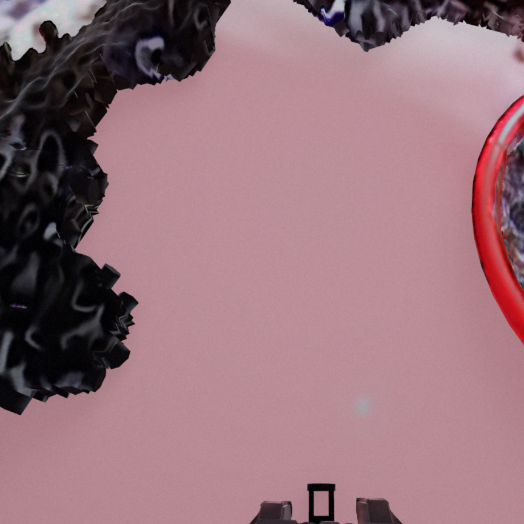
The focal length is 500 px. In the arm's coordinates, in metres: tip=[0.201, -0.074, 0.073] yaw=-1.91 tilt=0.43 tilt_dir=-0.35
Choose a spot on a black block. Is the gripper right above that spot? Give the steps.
Black block: at (328, 487)
Going straight down, the gripper lands at: (322, 505)
Offset right in the picture ≈ 0.003 m
Offset up in the picture ≈ 0.006 m
Picture right, in the arm's axes = (cos(yaw), sin(yaw)) = (cos(-1.91), sin(-1.91)) = (-0.333, -0.943)
Picture up, in the arm's axes = (-sin(yaw), cos(yaw)) = (0.943, -0.333)
Move = offset right · picture right + offset up · picture up = 0.003 · (-0.333, -0.943) + 0.006 · (0.943, -0.333) = (0.005, -0.005) m
Target = tip + move = (0.201, -0.074) + (0.005, -0.005) = (0.206, -0.079) m
Length of the move = √(0.005² + (-0.005)²) = 0.007 m
Lined up (within 0.02 m)? 0.007 < 0.02, so yes
